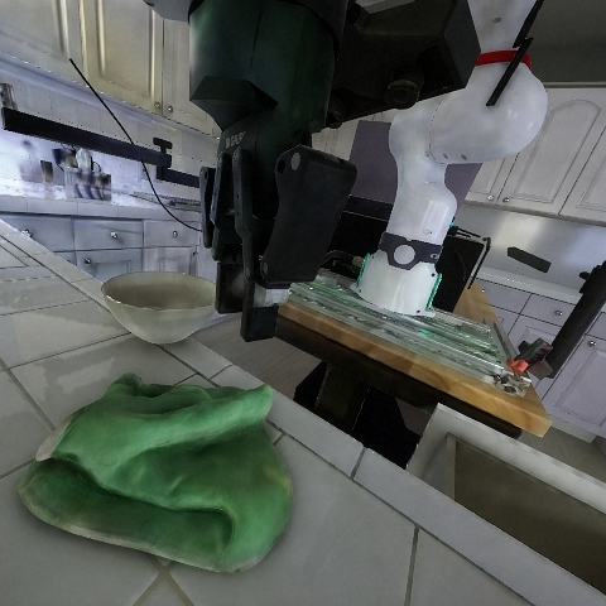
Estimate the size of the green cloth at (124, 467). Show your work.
Physical span ≈ 15.4 cm
Endpoints: (34, 460), (291, 482)
Span in pixels = √((291 − 34)² + (482 − 460)²) = 258 px
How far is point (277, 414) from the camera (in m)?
0.242
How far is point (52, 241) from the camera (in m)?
1.083
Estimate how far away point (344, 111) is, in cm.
19.9
